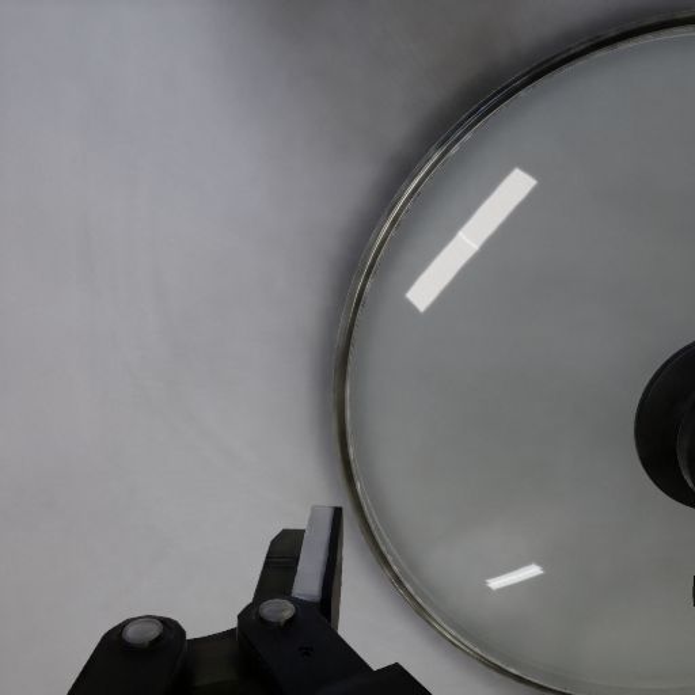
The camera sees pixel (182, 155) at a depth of 24.1 cm.
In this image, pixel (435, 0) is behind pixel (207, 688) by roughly 13.0 cm.
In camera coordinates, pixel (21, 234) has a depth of 24.7 cm.
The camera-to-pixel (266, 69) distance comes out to 23.5 cm.
